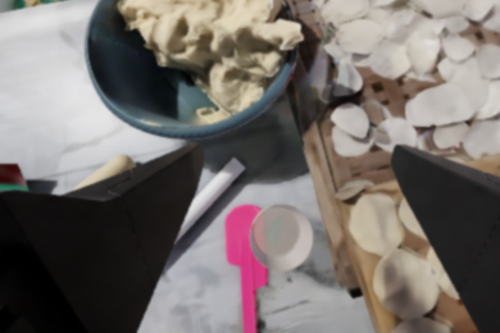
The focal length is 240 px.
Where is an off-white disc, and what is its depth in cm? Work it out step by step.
Position in the image: (437, 105)
Edges: (405, 111), (466, 99)
Apparent size = sqrt((466 - 405)^2 + (111 - 99)^2) = 62 px
Real size: about 7.2 cm
Distance = focal length * real size / apparent size = 240 * 7.2 / 62 = 27.9 cm
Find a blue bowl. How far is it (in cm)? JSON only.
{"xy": [108, 44], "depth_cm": 27.6}
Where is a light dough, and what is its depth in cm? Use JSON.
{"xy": [236, 14], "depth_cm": 25.1}
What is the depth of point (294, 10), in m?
0.334
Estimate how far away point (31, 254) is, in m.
0.041
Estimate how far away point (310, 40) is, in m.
0.323
